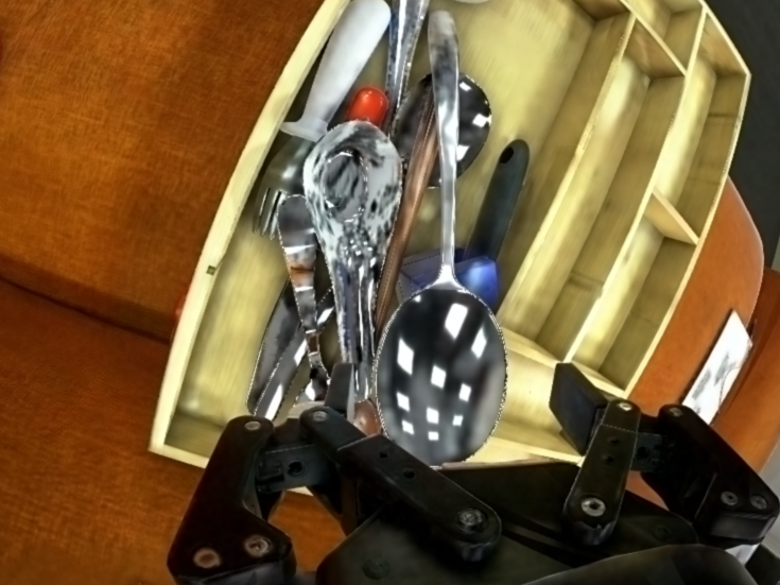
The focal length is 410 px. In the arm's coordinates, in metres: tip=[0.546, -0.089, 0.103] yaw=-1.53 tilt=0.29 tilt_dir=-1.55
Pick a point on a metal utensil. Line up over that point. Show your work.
Metal utensil: pixel (421, 386)
Going straight down, the gripper lands at: (431, 357)
Gap right in the picture ≈ -0.006 m
Gap up in the picture ≈ -0.014 m
Picture right, in the arm's axes = (cos(yaw), sin(yaw)) = (cos(-1.53), sin(-1.53)) = (0.041, -0.999)
Picture up, in the arm's axes = (-sin(yaw), cos(yaw)) = (0.999, 0.041)
Move = gap right × picture right + gap up × picture up = -0.006 × (0.041, -0.999) + (-0.014) × (0.999, 0.041) = (-0.014, 0.005) m
Goal = tip + move = (0.546, -0.089) + (-0.014, 0.005) = (0.532, -0.084) m
Distance to move = √((-0.014)² + 0.005²) = 0.015 m
Lined up before the move (within 0.02 m)? 0.015 < 0.02, so yes
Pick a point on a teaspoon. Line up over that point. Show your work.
Teaspoon: pixel (299, 265)
Going straight down, the gripper lands at: (431, 357)
Gap right in the picture ≈ -0.055 m
Gap up in the picture ≈ 0.039 m
Picture right, in the arm's axes = (cos(yaw), sin(yaw)) = (cos(-1.53), sin(-1.53)) = (0.041, -0.999)
Picture up, in the arm's axes = (-sin(yaw), cos(yaw)) = (0.999, 0.041)
Move = gap right × picture right + gap up × picture up = -0.055 × (0.041, -0.999) + 0.039 × (0.999, 0.041) = (0.037, 0.057) m
Goal = tip + move = (0.546, -0.089) + (0.037, 0.057) = (0.583, -0.032) m
Distance to move = √(0.037² + 0.057²) = 0.068 m
Lined up before the move (within 0.02 m)? 0.068 ≥ 0.02, so no
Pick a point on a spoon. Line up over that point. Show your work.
Spoon: pixel (349, 171)
Going straight down, the gripper lands at: (431, 357)
Gap right in the picture ≈ -0.031 m
Gap up in the picture ≈ 0.084 m
Picture right, in the arm's axes = (cos(yaw), sin(yaw)) = (cos(-1.53), sin(-1.53)) = (0.041, -0.999)
Picture up, in the arm's axes = (-sin(yaw), cos(yaw)) = (0.999, 0.041)
Move = gap right × picture right + gap up × picture up = -0.031 × (0.041, -0.999) + 0.084 × (0.999, 0.041) = (0.083, 0.034) m
Goal = tip + move = (0.546, -0.089) + (0.083, 0.034) = (0.629, -0.055) m
Distance to move = √(0.083² + 0.034²) = 0.090 m
Lined up before the move (within 0.02 m)? 0.090 ≥ 0.02, so no
